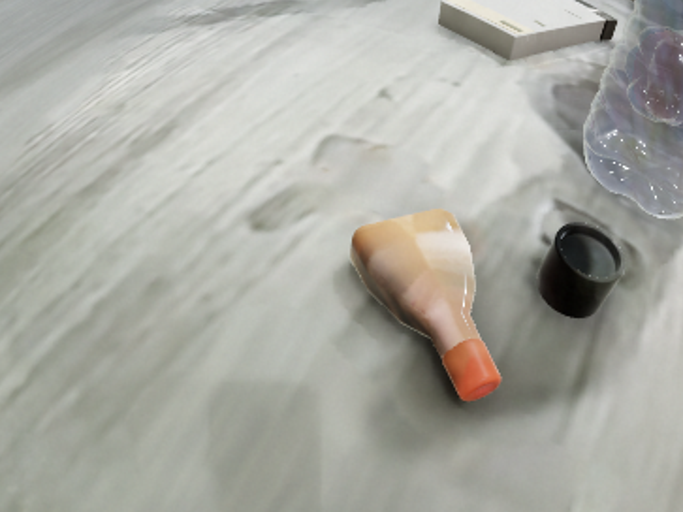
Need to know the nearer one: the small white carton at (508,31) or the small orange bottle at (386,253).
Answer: The small orange bottle
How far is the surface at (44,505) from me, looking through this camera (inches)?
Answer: ~4.4 inches
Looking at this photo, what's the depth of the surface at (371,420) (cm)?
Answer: ~13.2 centimeters
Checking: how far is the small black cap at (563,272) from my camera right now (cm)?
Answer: ~14.6 centimeters
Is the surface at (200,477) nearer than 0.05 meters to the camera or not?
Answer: No
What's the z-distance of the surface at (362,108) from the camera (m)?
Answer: ~0.222 meters
